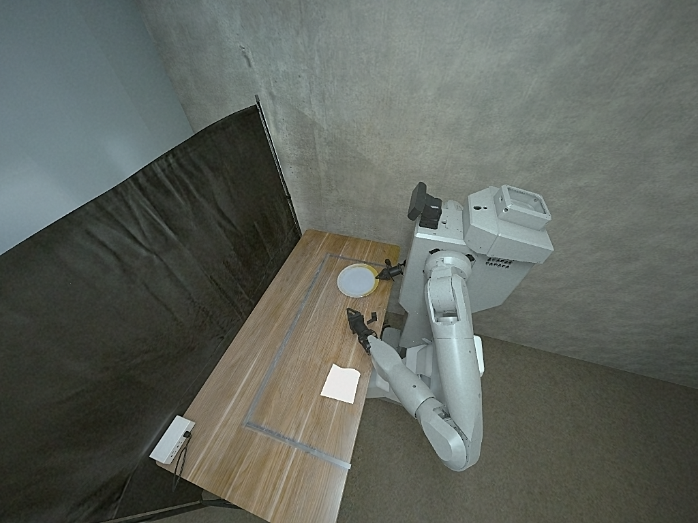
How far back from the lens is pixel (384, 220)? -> Estimated at 160.4 centimetres.
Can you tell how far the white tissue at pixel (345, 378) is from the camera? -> 110.9 centimetres.
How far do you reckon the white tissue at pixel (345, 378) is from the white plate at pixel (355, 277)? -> They're about 60.5 centimetres apart.
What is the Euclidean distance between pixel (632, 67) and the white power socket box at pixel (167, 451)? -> 220.2 centimetres or so.
